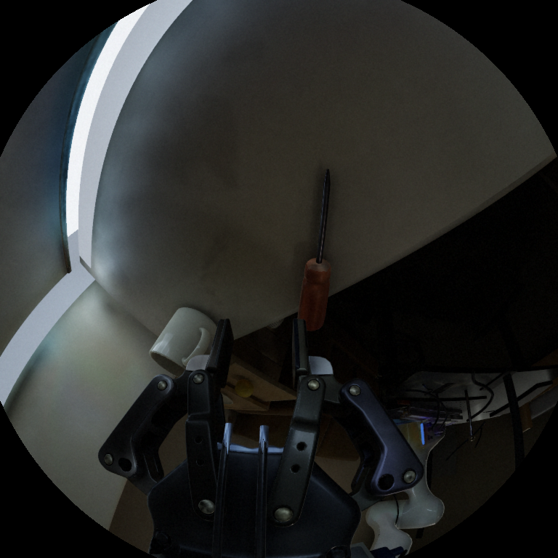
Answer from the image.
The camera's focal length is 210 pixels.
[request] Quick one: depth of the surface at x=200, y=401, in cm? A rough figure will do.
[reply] 8 centimetres or so.
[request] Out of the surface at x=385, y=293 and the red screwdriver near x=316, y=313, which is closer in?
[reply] The red screwdriver near x=316, y=313 sits closer.
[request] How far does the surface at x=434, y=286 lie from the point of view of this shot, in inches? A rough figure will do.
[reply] 41 inches.
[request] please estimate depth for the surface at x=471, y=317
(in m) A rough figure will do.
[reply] The camera is 1.08 metres from the surface at x=471, y=317.
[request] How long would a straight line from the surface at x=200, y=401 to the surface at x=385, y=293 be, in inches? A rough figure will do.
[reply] Just about 41 inches.
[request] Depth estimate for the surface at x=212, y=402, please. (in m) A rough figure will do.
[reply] Roughly 0.08 metres.
